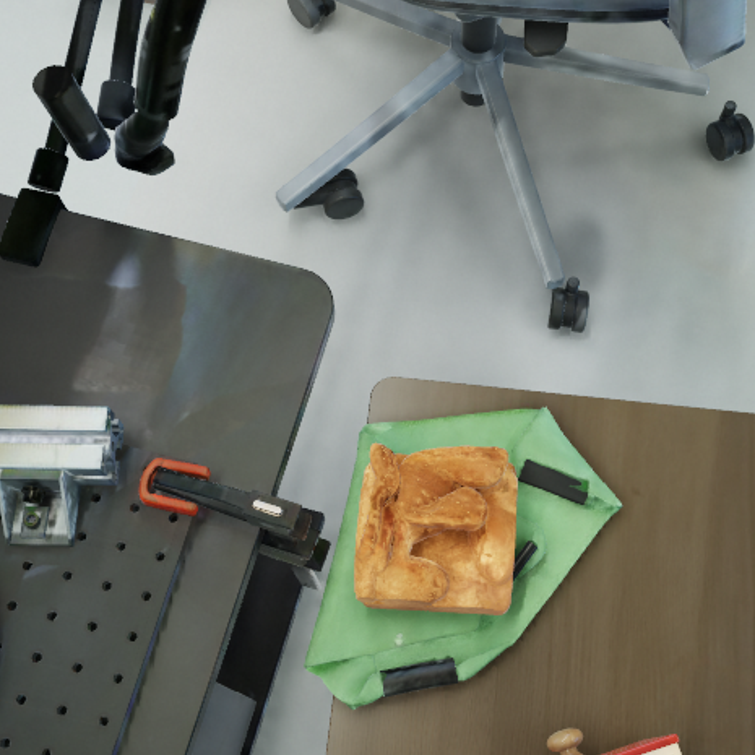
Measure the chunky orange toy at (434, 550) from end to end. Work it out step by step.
Physical size: about 10.7 cm
Edge pixels: (431, 611), (440, 448)
Apparent size = sqrt((440 - 431)^2 + (611 - 448)^2) = 163 px
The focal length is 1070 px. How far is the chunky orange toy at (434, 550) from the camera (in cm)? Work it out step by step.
Depth = focal length * physical size / apparent size = 1070 * 10.7 / 163 = 70.2 cm
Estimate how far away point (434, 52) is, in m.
1.733
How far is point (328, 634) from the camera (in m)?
0.717
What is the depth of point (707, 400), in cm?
156.2
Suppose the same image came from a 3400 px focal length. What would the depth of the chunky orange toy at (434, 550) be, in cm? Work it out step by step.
Depth = focal length * physical size / apparent size = 3400 * 10.7 / 163 = 223.2 cm
